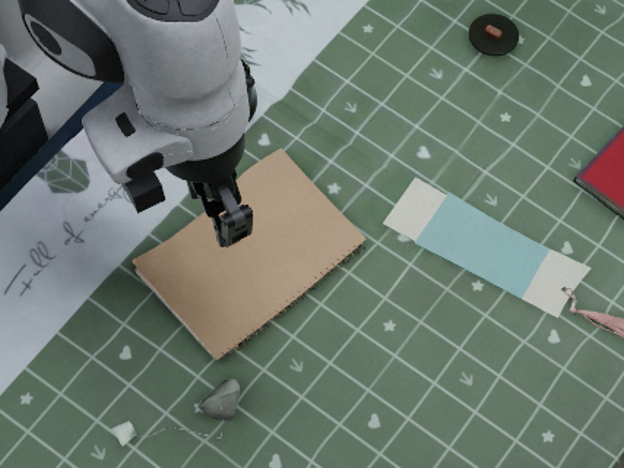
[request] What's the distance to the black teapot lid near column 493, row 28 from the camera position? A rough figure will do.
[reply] 1.4 m
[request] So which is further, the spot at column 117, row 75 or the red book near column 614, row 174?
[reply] the red book near column 614, row 174
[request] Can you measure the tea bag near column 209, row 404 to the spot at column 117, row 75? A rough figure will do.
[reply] 0.4 m
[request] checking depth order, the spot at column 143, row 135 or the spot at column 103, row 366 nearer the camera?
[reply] the spot at column 143, row 135
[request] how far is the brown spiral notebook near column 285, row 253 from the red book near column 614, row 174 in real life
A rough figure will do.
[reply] 0.4 m
